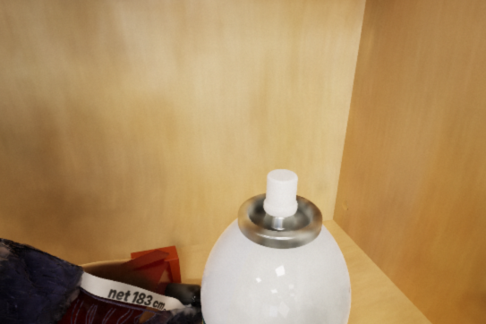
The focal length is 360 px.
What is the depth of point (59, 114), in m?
0.303
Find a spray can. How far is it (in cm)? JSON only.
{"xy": [305, 296], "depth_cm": 12.6}
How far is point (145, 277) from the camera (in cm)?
29.0
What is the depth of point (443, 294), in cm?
30.1
